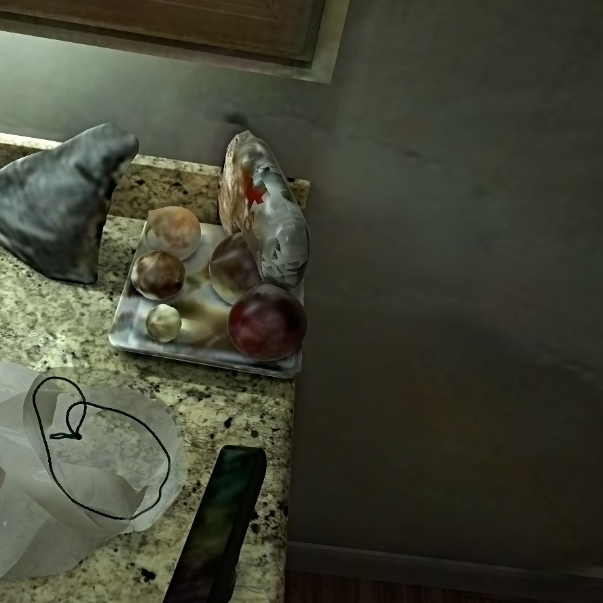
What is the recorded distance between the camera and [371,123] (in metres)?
1.46

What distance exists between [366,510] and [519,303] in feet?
2.04

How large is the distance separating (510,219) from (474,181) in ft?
0.30

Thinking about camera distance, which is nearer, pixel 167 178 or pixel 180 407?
pixel 180 407

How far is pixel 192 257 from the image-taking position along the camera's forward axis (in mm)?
1522

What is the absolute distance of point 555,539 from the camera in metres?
2.17

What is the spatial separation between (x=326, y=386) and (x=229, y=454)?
3.333 feet

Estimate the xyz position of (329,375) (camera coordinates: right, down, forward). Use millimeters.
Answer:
(47, 125, 1827)

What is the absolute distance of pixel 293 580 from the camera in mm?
2232

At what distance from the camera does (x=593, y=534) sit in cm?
214.9

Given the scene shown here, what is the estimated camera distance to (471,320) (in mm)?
1724

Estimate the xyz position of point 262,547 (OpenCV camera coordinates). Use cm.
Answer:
(-4.4, 27.8, 122.2)

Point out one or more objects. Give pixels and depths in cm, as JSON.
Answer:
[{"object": "food package", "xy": [267, 193], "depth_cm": 135.7}, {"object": "red onion", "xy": [269, 312], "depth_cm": 134.0}, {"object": "brown bulb", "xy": [157, 277], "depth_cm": 140.8}, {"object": "carrier bag", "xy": [83, 462], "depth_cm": 125.6}]

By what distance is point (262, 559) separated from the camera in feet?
3.97

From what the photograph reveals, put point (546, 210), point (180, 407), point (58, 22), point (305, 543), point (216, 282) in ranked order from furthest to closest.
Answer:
1. point (305, 543)
2. point (546, 210)
3. point (216, 282)
4. point (180, 407)
5. point (58, 22)

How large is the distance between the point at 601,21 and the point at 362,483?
102.2 centimetres

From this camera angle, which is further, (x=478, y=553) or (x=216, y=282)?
(x=478, y=553)

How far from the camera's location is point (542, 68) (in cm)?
138.9
